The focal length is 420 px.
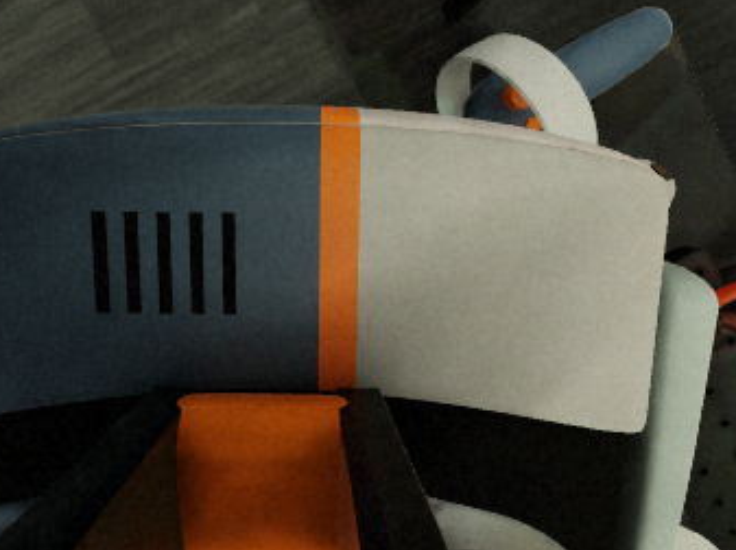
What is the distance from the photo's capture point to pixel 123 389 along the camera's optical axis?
6.7cm

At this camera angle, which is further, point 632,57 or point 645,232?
point 632,57

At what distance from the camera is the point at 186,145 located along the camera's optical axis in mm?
58

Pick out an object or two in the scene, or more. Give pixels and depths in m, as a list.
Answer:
- hand controller (560,88): 0.181 m

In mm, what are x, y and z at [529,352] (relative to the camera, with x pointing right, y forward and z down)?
(25, 75, 11)

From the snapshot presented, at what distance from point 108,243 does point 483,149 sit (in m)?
0.060

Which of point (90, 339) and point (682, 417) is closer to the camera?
point (90, 339)

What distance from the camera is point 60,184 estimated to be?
58 mm

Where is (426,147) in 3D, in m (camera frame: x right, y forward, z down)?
(0.008, 0.063, -0.020)

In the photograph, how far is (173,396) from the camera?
0.063 meters

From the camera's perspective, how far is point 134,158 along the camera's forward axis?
5.8 cm

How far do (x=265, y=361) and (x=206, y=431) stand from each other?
13 millimetres

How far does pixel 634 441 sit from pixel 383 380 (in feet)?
0.214

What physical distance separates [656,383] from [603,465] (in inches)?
0.82

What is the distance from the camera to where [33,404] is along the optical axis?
6.7 centimetres

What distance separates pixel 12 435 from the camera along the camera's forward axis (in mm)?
71

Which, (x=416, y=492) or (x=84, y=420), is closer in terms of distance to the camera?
(x=416, y=492)

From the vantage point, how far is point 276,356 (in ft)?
0.224
